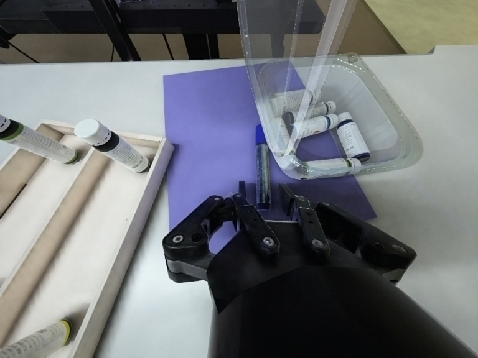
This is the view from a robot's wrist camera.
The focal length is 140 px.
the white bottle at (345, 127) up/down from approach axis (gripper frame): 2.7 inches up
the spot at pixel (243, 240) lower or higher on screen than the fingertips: lower
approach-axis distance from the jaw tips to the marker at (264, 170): 0.7 inches
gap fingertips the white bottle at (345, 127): 6.2 inches
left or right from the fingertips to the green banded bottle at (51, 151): left
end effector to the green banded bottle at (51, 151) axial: 0.7 inches
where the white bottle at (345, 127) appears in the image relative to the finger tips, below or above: above
